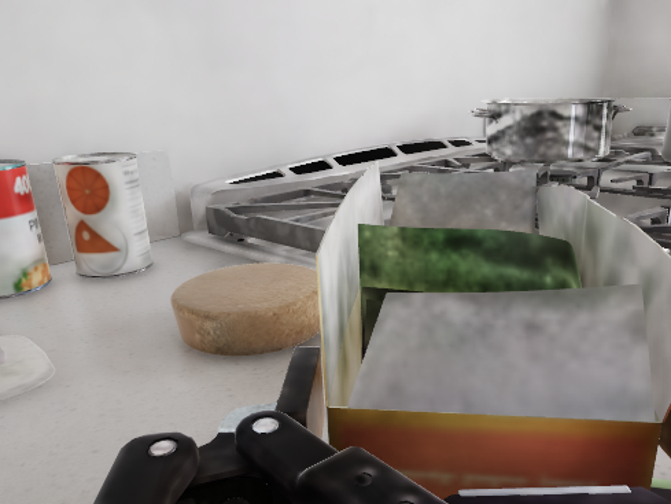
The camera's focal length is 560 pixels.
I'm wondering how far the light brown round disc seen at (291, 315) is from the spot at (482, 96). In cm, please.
95cm
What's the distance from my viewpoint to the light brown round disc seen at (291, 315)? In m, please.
0.38m
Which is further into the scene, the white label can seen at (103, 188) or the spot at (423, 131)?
the spot at (423, 131)
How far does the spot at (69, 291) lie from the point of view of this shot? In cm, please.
52cm
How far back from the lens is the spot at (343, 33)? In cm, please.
88cm
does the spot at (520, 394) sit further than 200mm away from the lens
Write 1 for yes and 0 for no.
0
